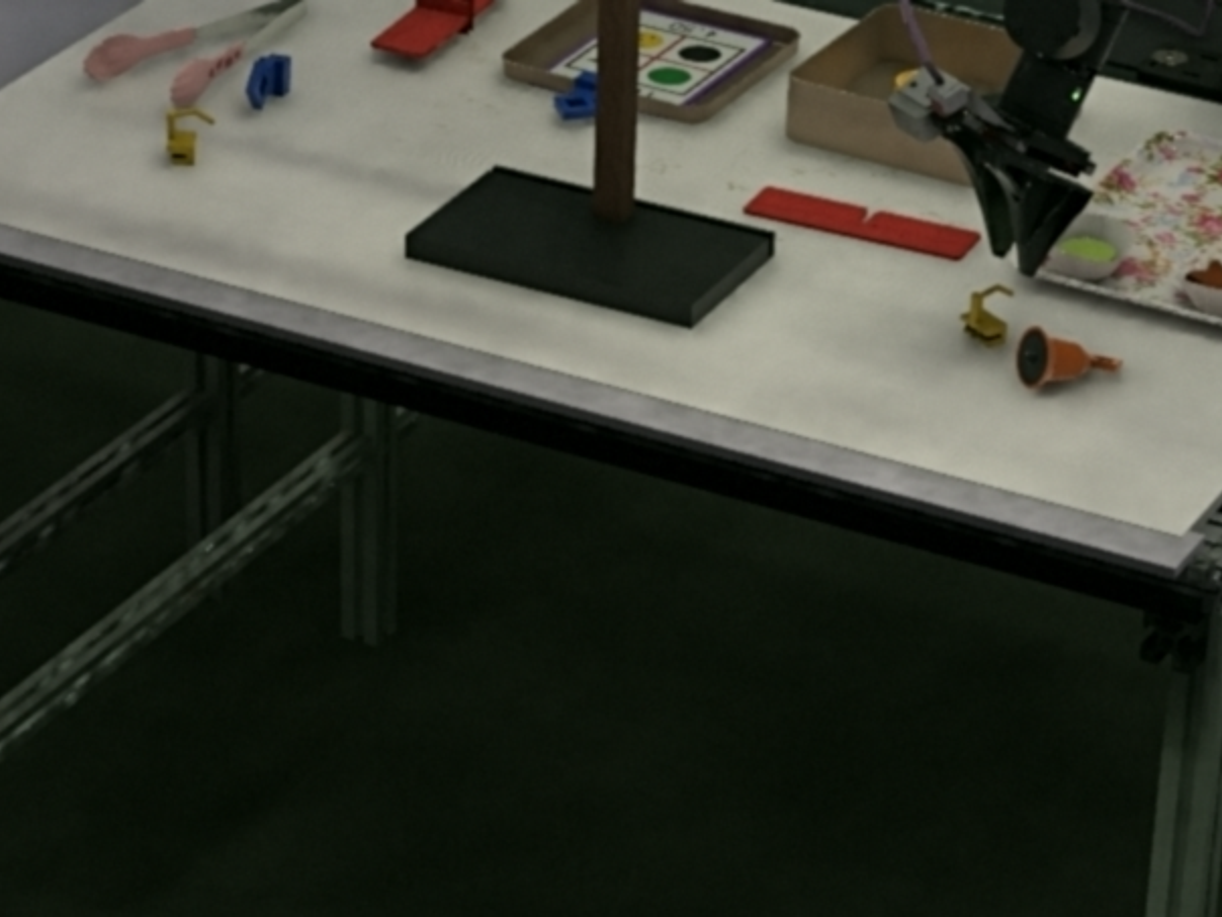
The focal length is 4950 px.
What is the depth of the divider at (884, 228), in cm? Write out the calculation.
True size ≈ 18.4 cm
Endpoints: (750, 198), (972, 248)
Size in the image = √((972 - 750)² + (248 - 198)²) = 228 px
Depth = focal length · true size / size in the image = 4950 · 18.4 / 228 = 399.5 cm
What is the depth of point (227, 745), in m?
4.571
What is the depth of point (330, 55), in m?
4.041
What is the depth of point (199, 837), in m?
4.435
